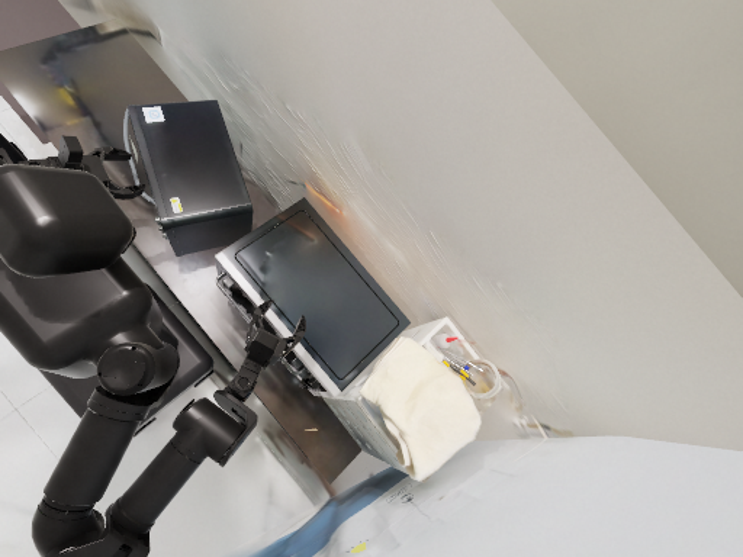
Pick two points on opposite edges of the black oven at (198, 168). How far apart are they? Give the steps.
True span ~ 26.9 cm
Endpoints: (149, 184), (236, 156)
Apparent span = sqrt((236 - 149)**2 + (184 - 156)**2) = 91 px
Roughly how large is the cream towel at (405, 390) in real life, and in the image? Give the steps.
True span ~ 29.2 cm
Endpoints: (379, 358), (455, 452)
Apparent span = sqrt((455 - 379)**2 + (452 - 358)**2) = 121 px
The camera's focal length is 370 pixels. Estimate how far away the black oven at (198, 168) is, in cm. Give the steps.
Distance from the camera = focal length * true span / apparent span = 370 * 26.9 / 91 = 109.4 cm
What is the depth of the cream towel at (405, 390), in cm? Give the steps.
Distance from the camera = focal length * true span / apparent span = 370 * 29.2 / 121 = 89.3 cm
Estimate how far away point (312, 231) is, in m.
1.138
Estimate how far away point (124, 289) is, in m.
0.626
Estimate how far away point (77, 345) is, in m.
0.586
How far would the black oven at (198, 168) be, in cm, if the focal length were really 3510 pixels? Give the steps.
Distance from the camera = focal length * true span / apparent span = 3510 * 26.9 / 91 = 1037.6 cm
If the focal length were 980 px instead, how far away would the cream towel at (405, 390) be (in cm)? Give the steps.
Distance from the camera = focal length * true span / apparent span = 980 * 29.2 / 121 = 236.5 cm
